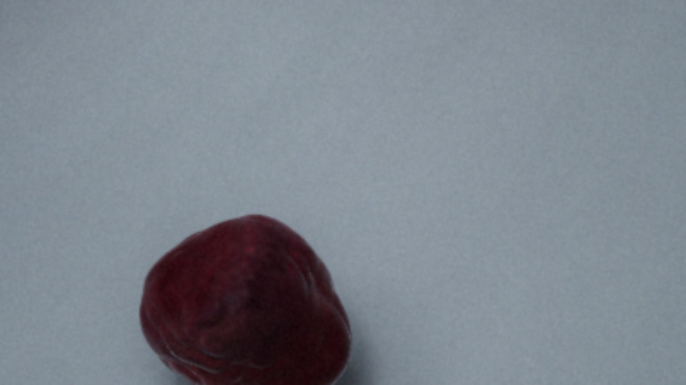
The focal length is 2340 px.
Operator: What's the z-distance of the spot at (451, 29) from the camera?
A. 30 centimeters
B. 57 centimeters
C. 109 centimeters
D. 209 centimeters
Robot: C. 109 centimeters
Operator: How much distance lies between the spot at (137, 103) and the dark red apple at (234, 329), point to point?
A. 37 centimeters
B. 7 centimeters
C. 12 centimeters
D. 21 centimeters
Robot: D. 21 centimeters
Operator: More than 40 centimeters between the camera and the dark red apple at (234, 329)?
A. No
B. Yes
Robot: B. Yes
Operator: What's the camera depth reading for the spot at (635, 384)?
A. 165 centimeters
B. 293 centimeters
C. 93 centimeters
Robot: C. 93 centimeters
Operator: From where this photo was taken, how far away is the spot at (605, 40)?
A. 205 centimeters
B. 109 centimeters
Robot: B. 109 centimeters
Operator: What's the depth to the spot at (171, 225)?
A. 294 centimeters
B. 100 centimeters
C. 172 centimeters
D. 59 centimeters
Robot: B. 100 centimeters
Operator: What's the distance from my viewpoint to the spot at (392, 147)?
A. 333 centimeters
B. 104 centimeters
C. 226 centimeters
D. 153 centimeters
Robot: B. 104 centimeters
